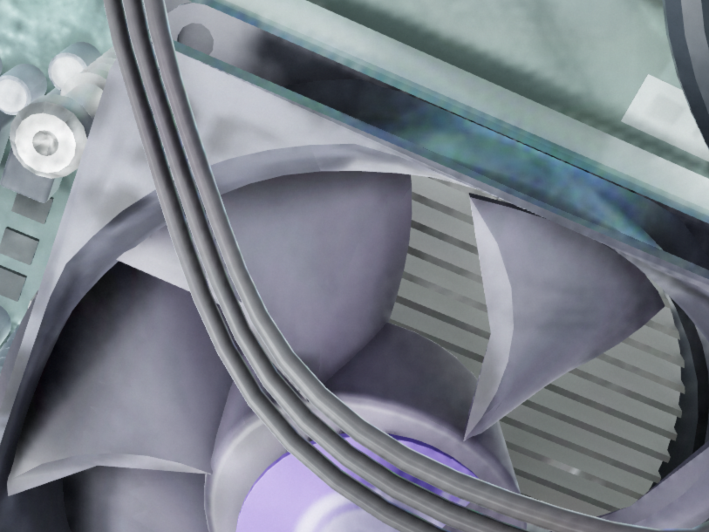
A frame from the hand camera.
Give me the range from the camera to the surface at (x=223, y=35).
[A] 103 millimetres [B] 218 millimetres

A

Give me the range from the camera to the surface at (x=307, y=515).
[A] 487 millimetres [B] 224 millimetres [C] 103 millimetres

C

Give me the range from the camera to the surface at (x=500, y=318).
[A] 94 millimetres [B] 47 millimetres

A

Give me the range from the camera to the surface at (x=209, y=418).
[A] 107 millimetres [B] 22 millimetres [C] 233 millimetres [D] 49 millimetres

A

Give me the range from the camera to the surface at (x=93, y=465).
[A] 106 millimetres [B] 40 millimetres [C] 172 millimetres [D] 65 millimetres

A

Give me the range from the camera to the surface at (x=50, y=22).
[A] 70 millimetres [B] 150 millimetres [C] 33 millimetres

B

